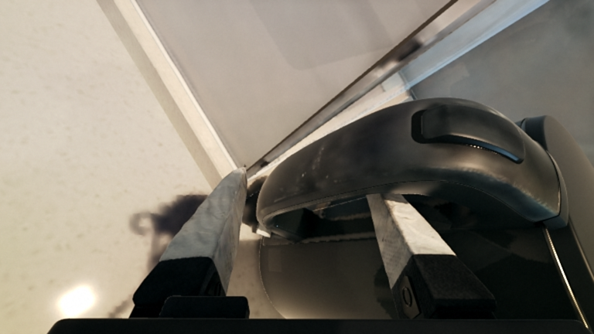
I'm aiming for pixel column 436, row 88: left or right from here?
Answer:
right
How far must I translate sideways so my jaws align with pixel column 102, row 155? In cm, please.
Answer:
left by 16.8cm
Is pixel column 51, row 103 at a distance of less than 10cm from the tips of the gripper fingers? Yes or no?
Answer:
no
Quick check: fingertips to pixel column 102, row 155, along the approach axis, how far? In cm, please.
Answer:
around 7.2cm
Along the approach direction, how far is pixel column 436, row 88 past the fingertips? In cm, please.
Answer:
around 34.1cm
